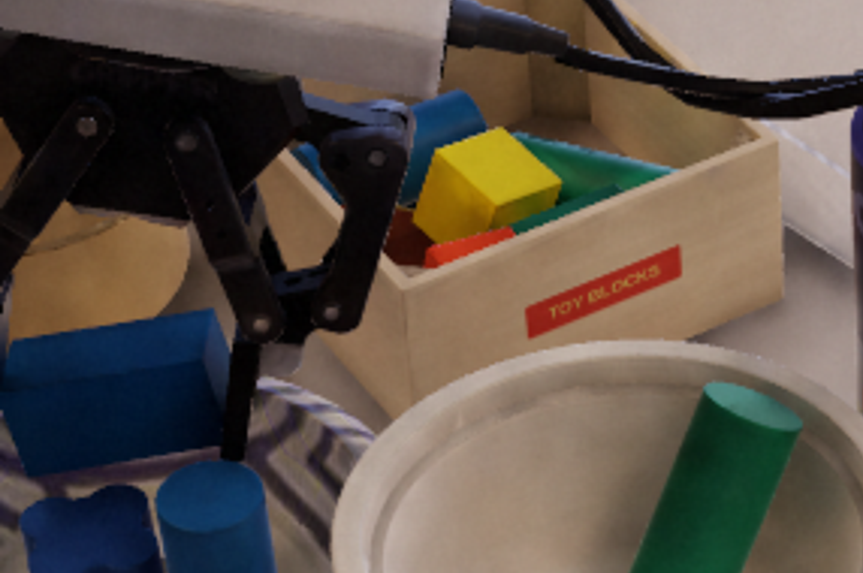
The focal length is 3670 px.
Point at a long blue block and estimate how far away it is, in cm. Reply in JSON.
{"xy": [119, 369], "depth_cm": 99.9}
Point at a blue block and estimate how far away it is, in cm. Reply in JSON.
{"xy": [76, 568], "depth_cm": 99.8}
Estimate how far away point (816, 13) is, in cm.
118.8
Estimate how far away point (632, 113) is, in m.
1.186
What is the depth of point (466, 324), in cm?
107.9
